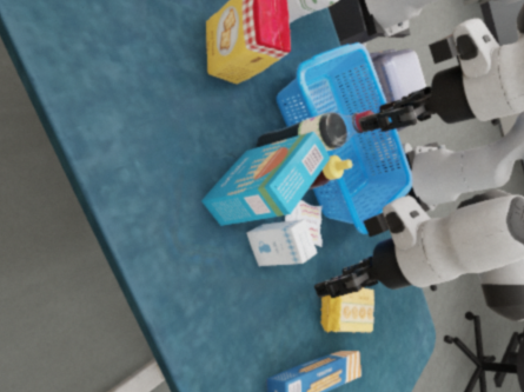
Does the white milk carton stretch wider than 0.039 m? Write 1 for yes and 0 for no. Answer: 1
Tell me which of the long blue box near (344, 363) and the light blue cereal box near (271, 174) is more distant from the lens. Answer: the long blue box
